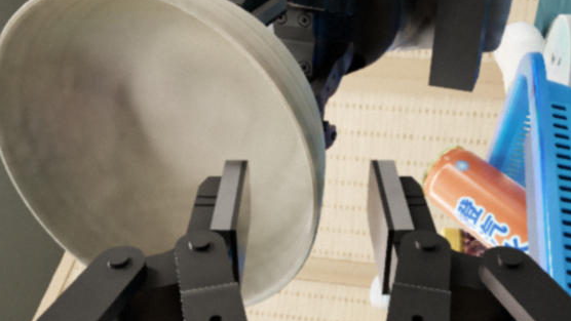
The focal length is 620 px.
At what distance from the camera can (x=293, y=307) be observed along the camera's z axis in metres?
1.463

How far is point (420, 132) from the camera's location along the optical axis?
4.504ft

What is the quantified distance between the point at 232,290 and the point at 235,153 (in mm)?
119

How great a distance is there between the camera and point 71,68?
0.743ft

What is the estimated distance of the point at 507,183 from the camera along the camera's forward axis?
1.613 feet

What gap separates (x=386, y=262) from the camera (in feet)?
0.528

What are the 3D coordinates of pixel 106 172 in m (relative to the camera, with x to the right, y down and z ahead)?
(-0.071, 0.005, 0.247)

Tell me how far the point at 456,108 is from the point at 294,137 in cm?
117.9

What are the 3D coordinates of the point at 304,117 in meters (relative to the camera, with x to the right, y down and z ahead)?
(0.005, -0.012, 0.172)

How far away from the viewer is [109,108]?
24.4 centimetres

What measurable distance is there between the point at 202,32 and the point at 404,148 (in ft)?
3.959

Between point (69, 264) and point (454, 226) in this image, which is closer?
point (454, 226)

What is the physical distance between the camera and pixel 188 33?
22.3 centimetres

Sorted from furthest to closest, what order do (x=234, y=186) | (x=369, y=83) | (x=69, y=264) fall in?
(x=69, y=264) > (x=369, y=83) > (x=234, y=186)

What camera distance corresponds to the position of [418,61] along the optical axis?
1.316 metres

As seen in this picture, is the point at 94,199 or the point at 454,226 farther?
the point at 454,226

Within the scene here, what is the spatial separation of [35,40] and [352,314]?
1.319 metres

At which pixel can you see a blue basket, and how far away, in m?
(535, 96), 0.385 m
